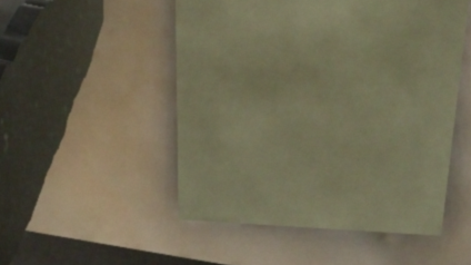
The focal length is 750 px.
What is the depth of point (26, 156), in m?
0.089
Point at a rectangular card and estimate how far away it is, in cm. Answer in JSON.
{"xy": [357, 116], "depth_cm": 17.3}
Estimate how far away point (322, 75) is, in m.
0.170
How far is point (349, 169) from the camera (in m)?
0.178
